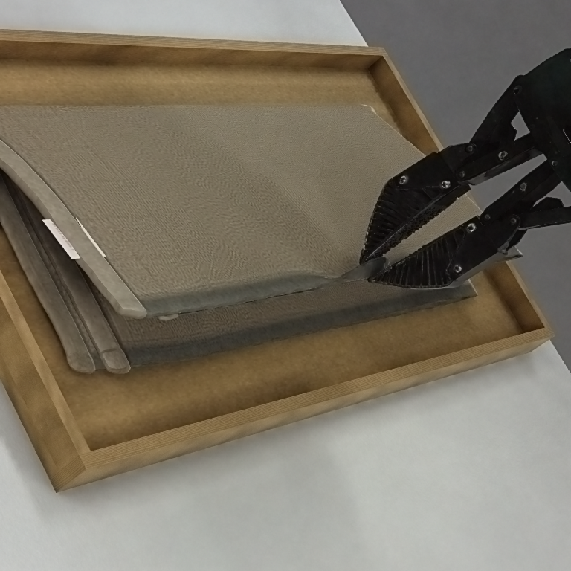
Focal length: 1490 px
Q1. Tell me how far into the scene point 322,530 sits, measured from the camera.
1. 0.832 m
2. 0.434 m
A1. 1

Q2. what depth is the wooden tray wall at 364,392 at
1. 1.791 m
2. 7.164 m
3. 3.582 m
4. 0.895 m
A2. 4

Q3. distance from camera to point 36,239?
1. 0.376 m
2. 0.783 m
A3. 2

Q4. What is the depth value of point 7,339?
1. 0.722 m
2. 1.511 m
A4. 1

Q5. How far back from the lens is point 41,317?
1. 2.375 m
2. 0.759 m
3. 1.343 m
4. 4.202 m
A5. 2

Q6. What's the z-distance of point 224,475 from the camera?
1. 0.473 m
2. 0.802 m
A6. 2

